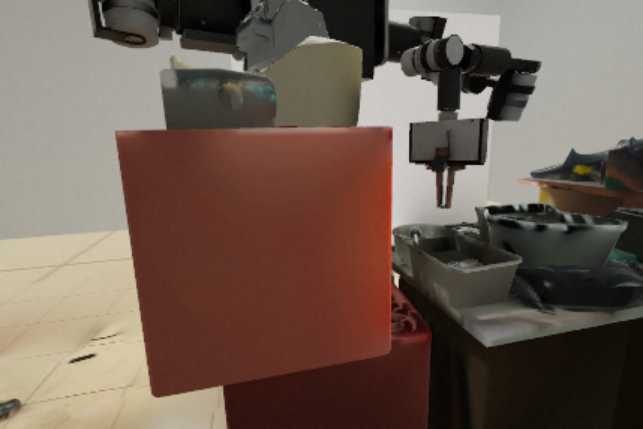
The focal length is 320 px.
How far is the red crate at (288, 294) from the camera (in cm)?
32.2
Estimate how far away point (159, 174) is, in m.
0.29
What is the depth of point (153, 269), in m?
0.30
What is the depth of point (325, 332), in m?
0.36
